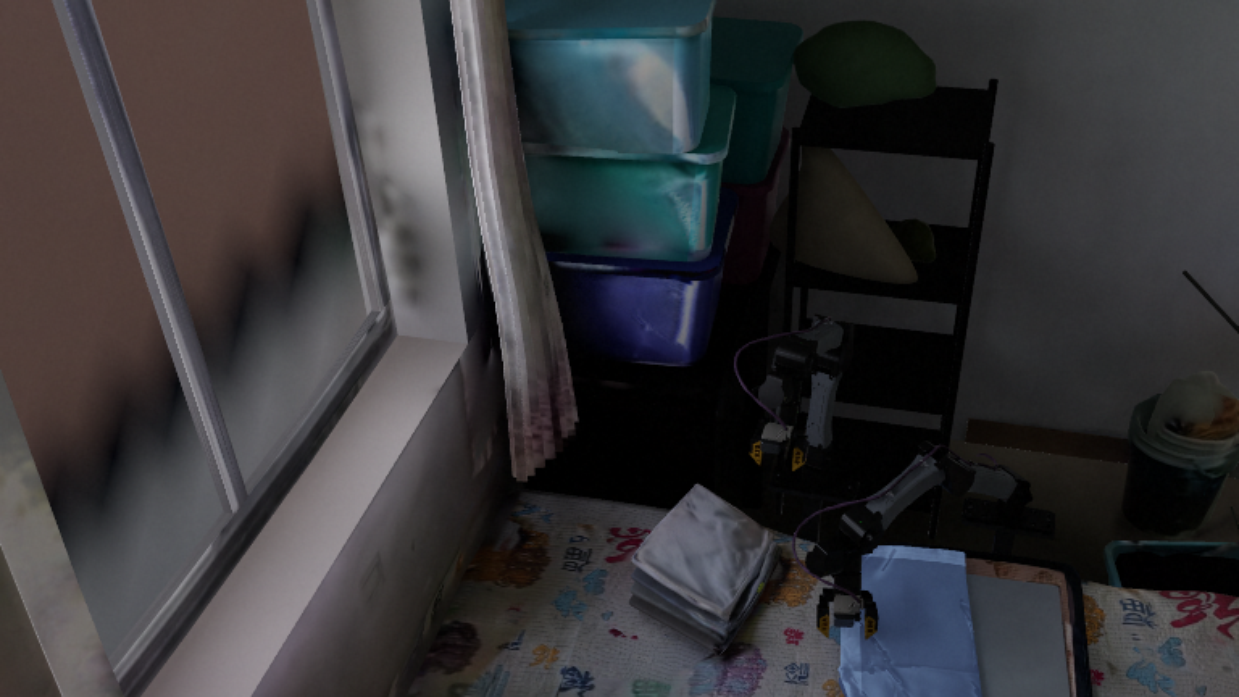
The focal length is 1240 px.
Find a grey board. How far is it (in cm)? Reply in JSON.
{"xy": [1009, 607], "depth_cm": 272.1}
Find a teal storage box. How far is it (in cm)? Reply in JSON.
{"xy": [660, 191], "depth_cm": 263.9}
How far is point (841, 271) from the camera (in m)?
3.125
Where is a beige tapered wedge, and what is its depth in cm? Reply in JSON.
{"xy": [855, 236], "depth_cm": 302.7}
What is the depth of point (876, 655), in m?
2.592
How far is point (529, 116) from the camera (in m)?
2.564
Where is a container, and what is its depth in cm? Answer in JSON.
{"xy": [1186, 425], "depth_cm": 325.9}
